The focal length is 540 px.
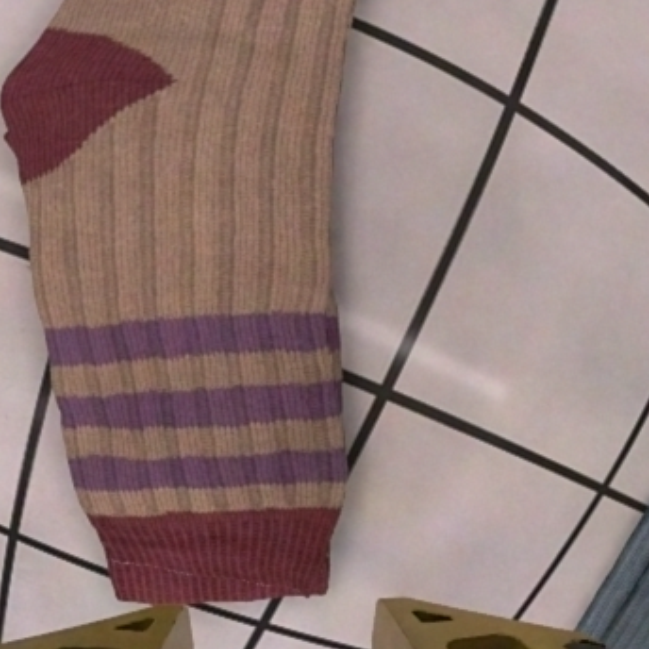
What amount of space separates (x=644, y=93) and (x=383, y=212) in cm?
10.8

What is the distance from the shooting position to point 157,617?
0.071 m

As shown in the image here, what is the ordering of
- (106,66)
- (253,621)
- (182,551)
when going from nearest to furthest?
1. (106,66)
2. (182,551)
3. (253,621)

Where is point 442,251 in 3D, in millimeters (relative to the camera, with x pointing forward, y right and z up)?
(159, 35, 22)

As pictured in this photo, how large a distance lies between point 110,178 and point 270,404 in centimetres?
7.8

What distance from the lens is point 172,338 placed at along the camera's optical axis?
0.144m

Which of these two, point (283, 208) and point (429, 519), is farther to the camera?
point (429, 519)

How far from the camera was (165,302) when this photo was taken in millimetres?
142

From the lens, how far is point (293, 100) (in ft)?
0.447

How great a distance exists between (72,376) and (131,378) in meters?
0.018

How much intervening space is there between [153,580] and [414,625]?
0.127 meters

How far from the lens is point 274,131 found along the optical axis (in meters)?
0.138

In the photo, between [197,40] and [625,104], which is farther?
[625,104]

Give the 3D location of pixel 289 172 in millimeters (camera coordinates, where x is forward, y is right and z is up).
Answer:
(140, -9, 41)

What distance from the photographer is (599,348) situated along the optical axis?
171 millimetres

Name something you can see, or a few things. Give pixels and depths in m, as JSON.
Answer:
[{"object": "striped sock", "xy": [129, 240], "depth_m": 0.138}]

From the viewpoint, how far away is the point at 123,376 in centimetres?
14.5

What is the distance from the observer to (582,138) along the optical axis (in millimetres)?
157
